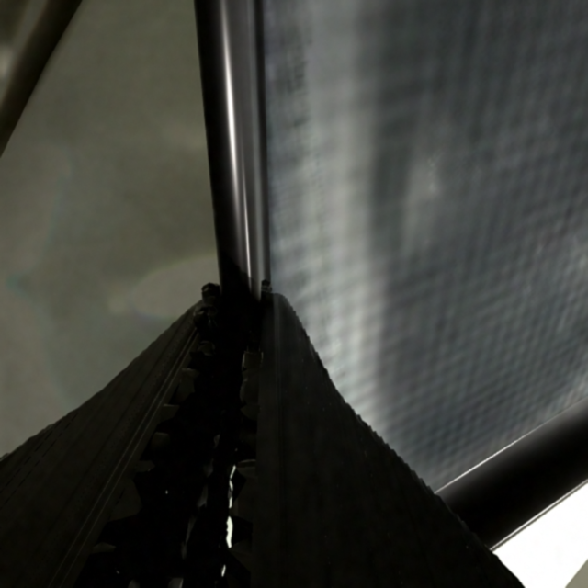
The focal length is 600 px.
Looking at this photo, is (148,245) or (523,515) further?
(148,245)

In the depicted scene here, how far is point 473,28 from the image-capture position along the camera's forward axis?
91 mm

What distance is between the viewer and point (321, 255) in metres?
0.099

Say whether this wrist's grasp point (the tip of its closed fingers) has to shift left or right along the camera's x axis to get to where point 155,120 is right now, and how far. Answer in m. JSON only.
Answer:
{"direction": "left", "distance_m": 0.056}

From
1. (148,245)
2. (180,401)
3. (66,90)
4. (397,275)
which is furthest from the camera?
(66,90)

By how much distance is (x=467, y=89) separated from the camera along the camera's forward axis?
0.320 ft

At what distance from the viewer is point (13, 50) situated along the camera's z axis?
1.024ft

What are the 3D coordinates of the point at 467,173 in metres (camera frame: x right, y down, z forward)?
(0.031, -0.022, 0.109)

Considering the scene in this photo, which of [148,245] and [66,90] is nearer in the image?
[148,245]

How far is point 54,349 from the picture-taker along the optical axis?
0.964 feet

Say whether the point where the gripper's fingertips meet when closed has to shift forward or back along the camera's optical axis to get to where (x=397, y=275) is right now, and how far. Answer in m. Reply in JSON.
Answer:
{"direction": "forward", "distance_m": 0.025}

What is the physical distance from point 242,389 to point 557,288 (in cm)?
12.2

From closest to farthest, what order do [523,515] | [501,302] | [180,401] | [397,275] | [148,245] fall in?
[180,401] → [397,275] → [501,302] → [523,515] → [148,245]

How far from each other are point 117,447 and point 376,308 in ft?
0.253

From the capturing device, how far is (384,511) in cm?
3.7

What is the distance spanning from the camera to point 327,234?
9.7 cm

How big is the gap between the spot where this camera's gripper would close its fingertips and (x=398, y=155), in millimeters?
37

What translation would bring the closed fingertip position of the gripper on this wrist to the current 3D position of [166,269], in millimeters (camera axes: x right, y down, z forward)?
(-47, -15, 166)

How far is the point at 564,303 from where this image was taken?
16.0cm

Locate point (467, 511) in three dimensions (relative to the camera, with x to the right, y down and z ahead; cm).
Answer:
(5.2, 6.6, 18.2)

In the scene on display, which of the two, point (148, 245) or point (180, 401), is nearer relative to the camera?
point (180, 401)

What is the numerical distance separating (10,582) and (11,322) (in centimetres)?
31.4

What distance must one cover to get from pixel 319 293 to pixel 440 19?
4.6 cm

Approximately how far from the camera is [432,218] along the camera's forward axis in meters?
0.110

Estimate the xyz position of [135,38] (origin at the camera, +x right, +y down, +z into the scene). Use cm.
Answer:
(-7.6, -12.3, 29.0)

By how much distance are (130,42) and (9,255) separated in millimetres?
128

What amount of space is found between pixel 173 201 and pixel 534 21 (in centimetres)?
18.4
